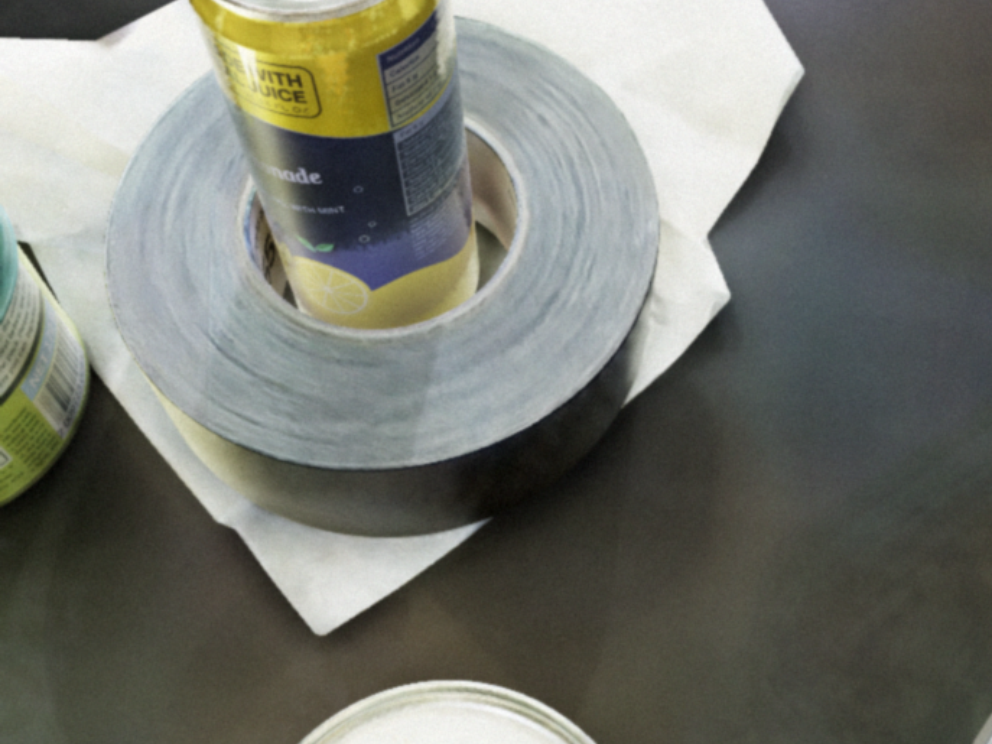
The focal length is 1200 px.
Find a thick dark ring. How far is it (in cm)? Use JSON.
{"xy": [537, 142], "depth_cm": 34.7}
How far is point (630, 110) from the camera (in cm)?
40.9
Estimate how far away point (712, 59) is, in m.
0.41
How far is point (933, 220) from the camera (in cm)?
39.1
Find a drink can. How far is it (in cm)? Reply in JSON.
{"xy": [387, 208], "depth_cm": 29.6}
